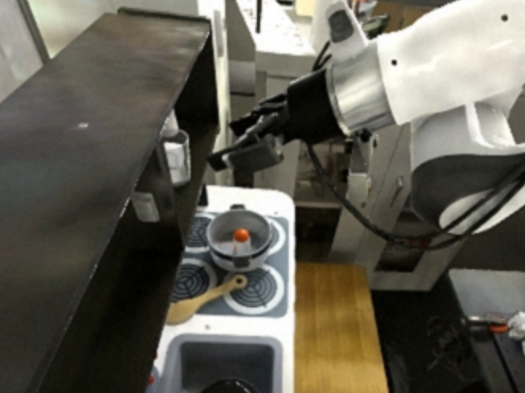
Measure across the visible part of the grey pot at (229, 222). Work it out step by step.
True size ≈ 13.0 cm
Edge pixels: (209, 223), (267, 255)
Size in the image = √((267 - 209)² + (255 - 223)²) = 66 px
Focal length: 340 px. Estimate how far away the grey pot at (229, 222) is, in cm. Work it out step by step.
Depth = focal length · true size / size in the image = 340 · 13.0 / 66 = 67.0 cm
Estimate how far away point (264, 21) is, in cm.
102.9
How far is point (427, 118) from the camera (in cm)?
35.9
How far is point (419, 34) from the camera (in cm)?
29.2
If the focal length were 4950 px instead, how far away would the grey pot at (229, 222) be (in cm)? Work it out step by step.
Depth = focal length · true size / size in the image = 4950 · 13.0 / 66 = 975.0 cm
